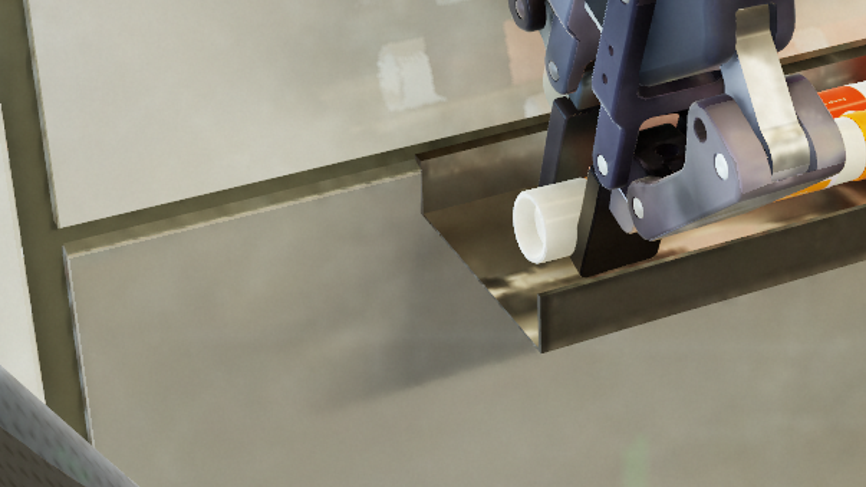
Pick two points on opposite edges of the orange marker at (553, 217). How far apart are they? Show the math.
Physical size ≈ 1.8 cm
Edge pixels: (546, 185), (563, 257)
Size in the image = sqrt((563 - 546)^2 + (257 - 185)^2) = 74 px
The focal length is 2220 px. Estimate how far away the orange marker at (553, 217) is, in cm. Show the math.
Distance = focal length * physical size / size in the image = 2220 * 1.8 / 74 = 54.0 cm
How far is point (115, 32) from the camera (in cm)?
51.6
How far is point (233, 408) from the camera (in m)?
0.58
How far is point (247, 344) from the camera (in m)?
0.57
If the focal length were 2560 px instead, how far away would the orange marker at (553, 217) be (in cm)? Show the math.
Distance = focal length * physical size / size in the image = 2560 * 1.8 / 74 = 62.3 cm
